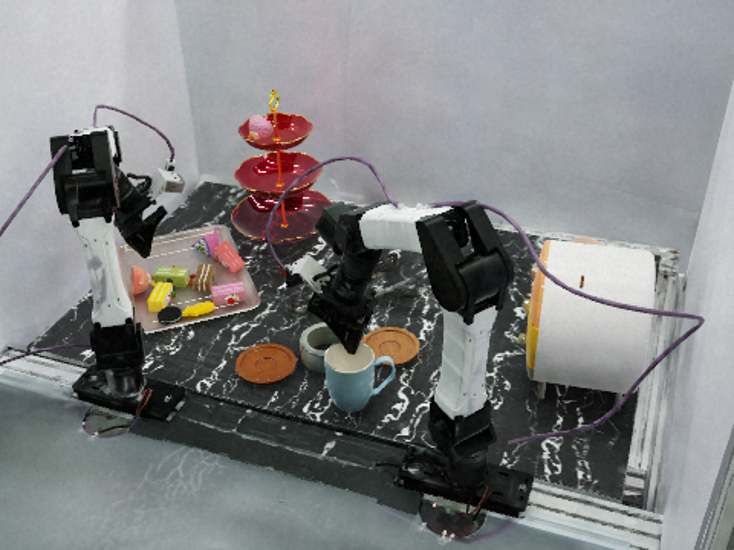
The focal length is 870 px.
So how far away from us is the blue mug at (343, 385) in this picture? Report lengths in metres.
~1.43 m.

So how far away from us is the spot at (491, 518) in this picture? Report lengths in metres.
~1.30 m.

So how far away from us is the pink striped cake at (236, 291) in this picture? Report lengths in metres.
~1.74 m.

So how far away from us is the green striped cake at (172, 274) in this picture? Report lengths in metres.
~1.79 m.

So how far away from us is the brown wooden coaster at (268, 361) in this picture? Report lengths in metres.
~1.60 m.

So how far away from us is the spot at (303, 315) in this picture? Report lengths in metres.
~1.71 m.

